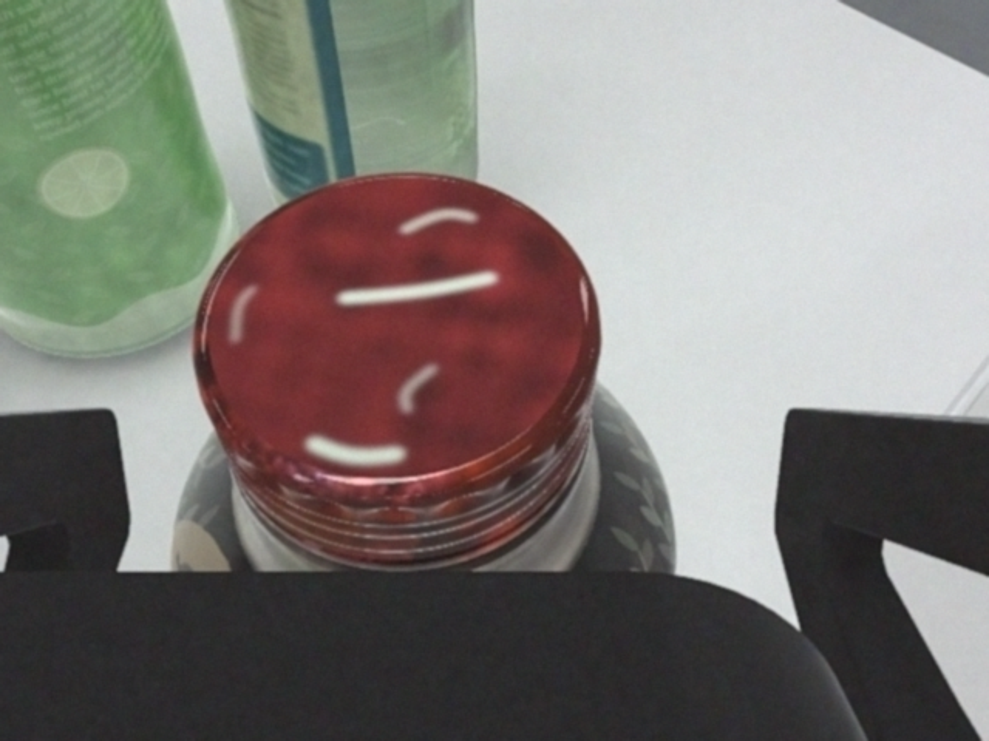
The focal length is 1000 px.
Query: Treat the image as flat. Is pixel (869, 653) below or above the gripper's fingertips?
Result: below
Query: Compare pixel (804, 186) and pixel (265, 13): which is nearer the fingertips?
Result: pixel (265, 13)
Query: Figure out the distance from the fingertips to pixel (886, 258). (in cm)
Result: about 19.7 cm
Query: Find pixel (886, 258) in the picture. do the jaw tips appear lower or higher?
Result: lower
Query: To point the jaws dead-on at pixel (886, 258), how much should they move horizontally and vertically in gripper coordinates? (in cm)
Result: right 10.8 cm, down 1.9 cm
